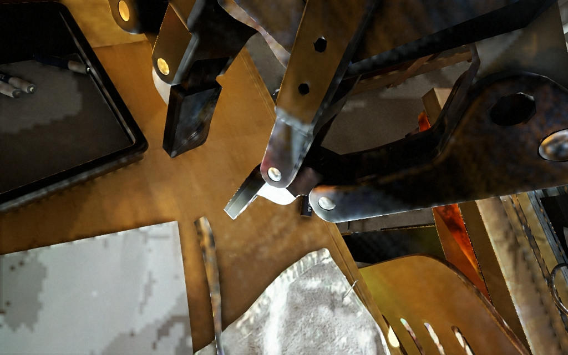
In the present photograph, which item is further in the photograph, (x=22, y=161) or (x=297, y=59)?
(x=22, y=161)

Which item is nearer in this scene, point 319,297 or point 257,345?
point 257,345

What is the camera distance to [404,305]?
13.25 inches

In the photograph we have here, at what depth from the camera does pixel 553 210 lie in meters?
0.31

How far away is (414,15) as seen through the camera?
0.126 ft

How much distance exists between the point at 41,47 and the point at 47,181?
0.17 meters

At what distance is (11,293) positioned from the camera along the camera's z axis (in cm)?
18.2

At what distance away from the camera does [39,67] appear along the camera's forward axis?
223 mm

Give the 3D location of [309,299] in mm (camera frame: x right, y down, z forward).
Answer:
(28, 134, 233)

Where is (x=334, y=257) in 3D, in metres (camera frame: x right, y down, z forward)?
(0.061, 0.097, 0.260)

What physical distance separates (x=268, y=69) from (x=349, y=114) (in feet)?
1.85

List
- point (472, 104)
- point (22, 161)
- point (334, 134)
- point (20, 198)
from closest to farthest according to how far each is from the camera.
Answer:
1. point (472, 104)
2. point (20, 198)
3. point (22, 161)
4. point (334, 134)

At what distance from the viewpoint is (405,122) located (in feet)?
4.65

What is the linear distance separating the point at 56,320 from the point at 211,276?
12.9cm

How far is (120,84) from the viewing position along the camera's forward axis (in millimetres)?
257

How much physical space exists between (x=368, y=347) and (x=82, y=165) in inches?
12.96

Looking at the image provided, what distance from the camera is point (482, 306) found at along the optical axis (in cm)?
24.3

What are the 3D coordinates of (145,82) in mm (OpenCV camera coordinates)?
(-173, -118, 265)

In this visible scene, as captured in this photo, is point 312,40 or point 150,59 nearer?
point 312,40

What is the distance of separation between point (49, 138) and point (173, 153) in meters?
0.21

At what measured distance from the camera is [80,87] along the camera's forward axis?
23.2 cm

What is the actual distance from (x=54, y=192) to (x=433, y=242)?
595mm

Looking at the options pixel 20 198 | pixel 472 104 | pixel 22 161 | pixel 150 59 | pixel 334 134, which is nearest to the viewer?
pixel 472 104
